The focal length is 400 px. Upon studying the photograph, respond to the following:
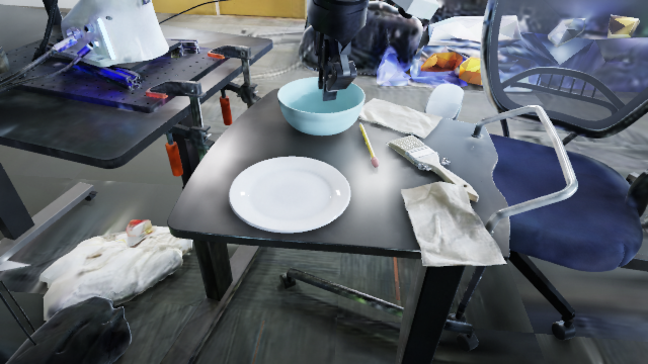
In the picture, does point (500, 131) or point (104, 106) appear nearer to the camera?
point (104, 106)

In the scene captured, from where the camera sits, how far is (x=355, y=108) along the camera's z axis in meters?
0.746

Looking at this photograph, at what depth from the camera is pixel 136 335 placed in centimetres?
120.5

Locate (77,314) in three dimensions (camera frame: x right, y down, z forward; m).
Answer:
(-0.696, 0.376, 1.136)

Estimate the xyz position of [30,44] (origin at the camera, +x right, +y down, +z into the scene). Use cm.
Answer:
(-67.5, -31.6, 92.7)

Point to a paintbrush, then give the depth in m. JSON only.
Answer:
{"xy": [428, 161], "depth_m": 0.705}

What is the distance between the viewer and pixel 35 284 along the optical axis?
1.344 meters

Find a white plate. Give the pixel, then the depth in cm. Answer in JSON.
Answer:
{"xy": [303, 184], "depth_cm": 66.0}

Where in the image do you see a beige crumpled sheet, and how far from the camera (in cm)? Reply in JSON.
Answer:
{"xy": [441, 233], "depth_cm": 56.9}

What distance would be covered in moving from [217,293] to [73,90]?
0.697 m

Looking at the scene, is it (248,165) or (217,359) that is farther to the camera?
(217,359)

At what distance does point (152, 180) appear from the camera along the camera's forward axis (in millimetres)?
1815

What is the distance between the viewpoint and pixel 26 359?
1.051 m

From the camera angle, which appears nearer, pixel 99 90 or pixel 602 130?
pixel 99 90

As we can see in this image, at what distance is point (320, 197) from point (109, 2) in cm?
52.7

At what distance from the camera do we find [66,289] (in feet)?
4.090

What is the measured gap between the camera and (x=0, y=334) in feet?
3.929

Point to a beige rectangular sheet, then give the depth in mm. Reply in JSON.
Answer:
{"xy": [418, 124], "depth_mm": 827}

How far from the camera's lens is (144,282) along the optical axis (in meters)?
1.292

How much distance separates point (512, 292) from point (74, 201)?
1676 mm

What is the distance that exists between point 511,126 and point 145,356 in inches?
83.22
